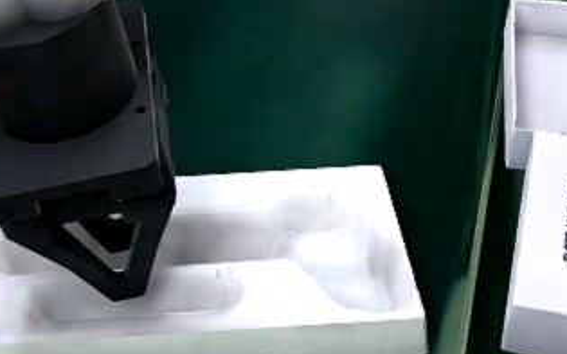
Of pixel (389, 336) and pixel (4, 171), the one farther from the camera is pixel (389, 336).
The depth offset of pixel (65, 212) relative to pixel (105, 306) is -77 millimeters.
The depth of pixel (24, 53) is 457 millimeters.
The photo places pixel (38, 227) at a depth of 501 millimeters.
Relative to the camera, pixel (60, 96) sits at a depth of 471 millimeters.
